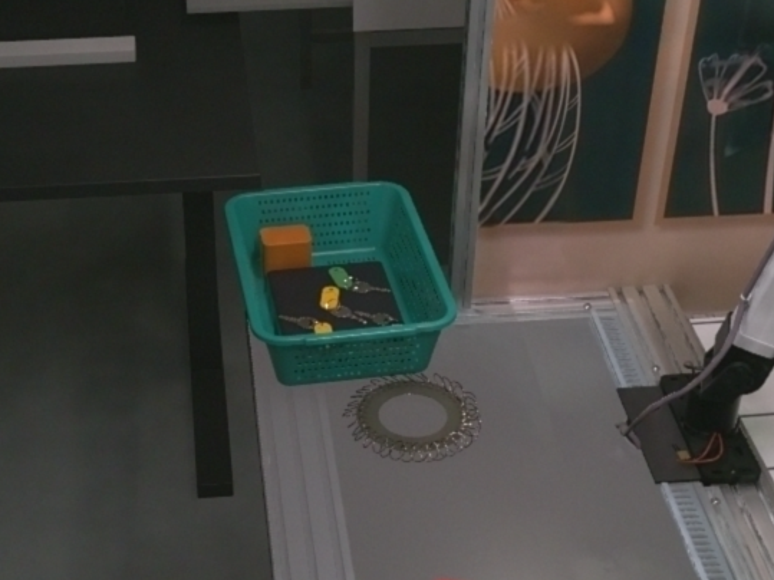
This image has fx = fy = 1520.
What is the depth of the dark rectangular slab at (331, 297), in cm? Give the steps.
Actual size ≈ 16.6 cm
Opposite edges: (271, 303), (393, 292)
Size in pixels = √((393 - 271)² + (303 - 292)²) = 122 px
Distance = focal length · actual size / size in pixels = 1520 · 16.6 / 122 = 206.8 cm
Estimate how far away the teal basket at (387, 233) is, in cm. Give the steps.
Actual size ≈ 25.9 cm
Opposite edges: (242, 291), (440, 271)
Size in pixels = √((440 - 242)² + (291 - 271)²) = 199 px
Distance = focal length · actual size / size in pixels = 1520 · 25.9 / 199 = 197.8 cm
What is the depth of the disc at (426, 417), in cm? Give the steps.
Actual size ≈ 15.4 cm
Opposite edges: (356, 417), (480, 417)
Size in pixels = 480 - 356 = 124 px
Distance = focal length · actual size / size in pixels = 1520 · 15.4 / 124 = 188.8 cm
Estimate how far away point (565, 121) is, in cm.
195.9
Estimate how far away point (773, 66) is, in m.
1.940
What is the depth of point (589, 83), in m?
1.930
